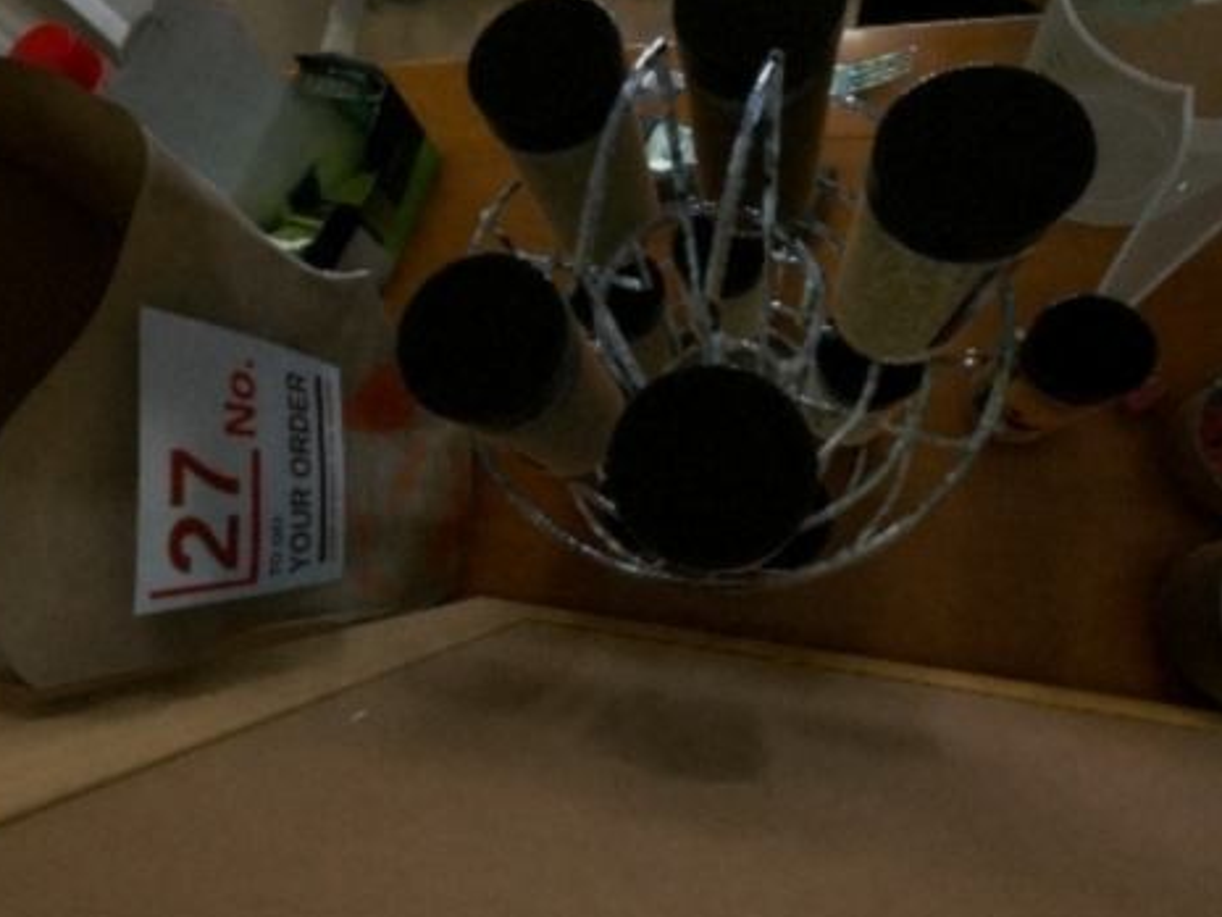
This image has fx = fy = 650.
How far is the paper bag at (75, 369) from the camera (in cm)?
14.4
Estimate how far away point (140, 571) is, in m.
0.139
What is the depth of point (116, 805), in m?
0.106
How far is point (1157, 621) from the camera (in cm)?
30.2
